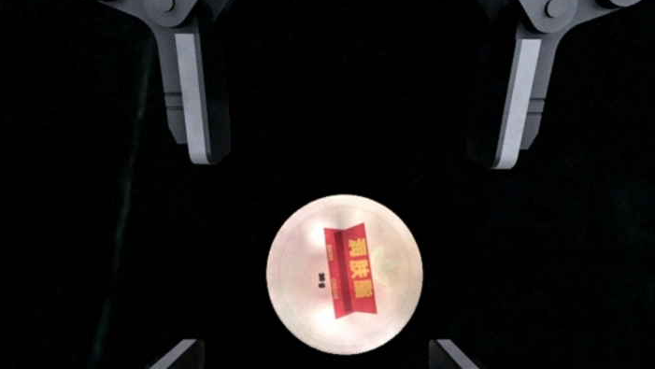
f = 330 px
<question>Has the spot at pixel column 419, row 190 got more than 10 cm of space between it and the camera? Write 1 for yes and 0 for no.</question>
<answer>1</answer>
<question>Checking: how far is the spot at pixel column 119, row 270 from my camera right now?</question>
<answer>18.3 cm</answer>
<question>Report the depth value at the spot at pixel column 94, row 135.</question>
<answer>19.0 cm</answer>
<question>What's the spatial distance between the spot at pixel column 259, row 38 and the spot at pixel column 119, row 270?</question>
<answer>15.3 cm</answer>
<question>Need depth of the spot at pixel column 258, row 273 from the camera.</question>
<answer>18.3 cm</answer>
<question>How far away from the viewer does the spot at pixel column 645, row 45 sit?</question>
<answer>19.6 cm</answer>
